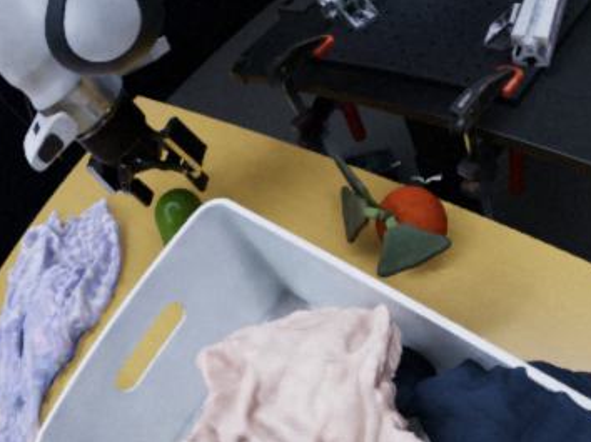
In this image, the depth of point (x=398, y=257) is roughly three hundred ninety millimetres.
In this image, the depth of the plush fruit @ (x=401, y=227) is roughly four hundred thirty-four millimetres.
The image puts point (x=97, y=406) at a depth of four hundred thirty-six millimetres.
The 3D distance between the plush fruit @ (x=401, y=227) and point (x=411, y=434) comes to two hundred fifty-five millimetres.
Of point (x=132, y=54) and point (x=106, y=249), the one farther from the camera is point (x=106, y=249).
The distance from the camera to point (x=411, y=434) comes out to one hundred ninety-eight millimetres.
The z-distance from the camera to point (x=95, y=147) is five hundred thirty-nine millimetres.
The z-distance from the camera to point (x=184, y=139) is five hundred seventy-one millimetres.
